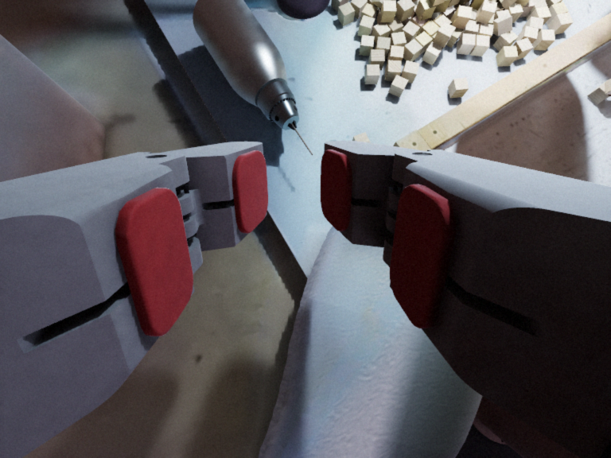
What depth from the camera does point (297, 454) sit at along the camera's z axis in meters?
0.171

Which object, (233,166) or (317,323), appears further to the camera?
(317,323)

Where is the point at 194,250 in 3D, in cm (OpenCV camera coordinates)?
(-3.6, 0.7, 9.3)

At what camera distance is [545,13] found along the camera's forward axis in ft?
0.741

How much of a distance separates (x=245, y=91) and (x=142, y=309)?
0.595ft

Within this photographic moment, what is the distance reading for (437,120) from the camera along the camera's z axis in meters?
0.214

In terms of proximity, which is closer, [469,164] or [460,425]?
[469,164]

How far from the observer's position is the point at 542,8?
0.227 metres

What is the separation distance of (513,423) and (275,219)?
629 millimetres

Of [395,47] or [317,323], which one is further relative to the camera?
[395,47]

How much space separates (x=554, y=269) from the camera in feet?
0.132

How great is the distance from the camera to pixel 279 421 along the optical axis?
0.175 meters

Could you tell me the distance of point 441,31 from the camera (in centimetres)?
21.3

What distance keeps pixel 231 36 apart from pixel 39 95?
0.417 feet

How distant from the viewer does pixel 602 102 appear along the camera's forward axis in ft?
0.730

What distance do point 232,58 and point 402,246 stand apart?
185mm

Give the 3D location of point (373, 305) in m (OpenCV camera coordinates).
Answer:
(0.042, 0.047, 0.176)
